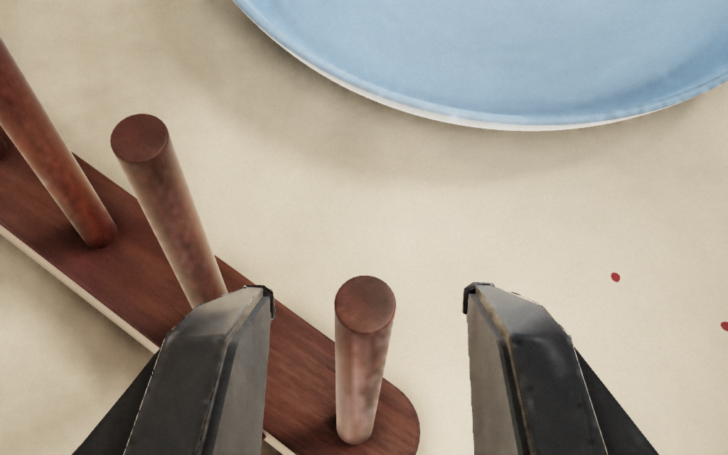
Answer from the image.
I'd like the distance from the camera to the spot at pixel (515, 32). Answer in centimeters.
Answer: Estimated at 24 centimeters.
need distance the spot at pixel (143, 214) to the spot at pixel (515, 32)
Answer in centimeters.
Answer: It's about 12 centimeters.
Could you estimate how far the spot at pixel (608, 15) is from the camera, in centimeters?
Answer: Maybe 24 centimeters.
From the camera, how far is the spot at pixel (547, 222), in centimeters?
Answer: It's roughly 22 centimeters from the lens.
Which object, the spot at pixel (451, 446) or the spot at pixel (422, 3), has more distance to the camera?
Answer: The spot at pixel (422, 3) lies farther out.
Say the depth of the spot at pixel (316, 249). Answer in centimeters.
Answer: Depth: 21 centimeters.
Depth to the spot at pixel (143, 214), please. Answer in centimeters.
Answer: Approximately 19 centimeters.
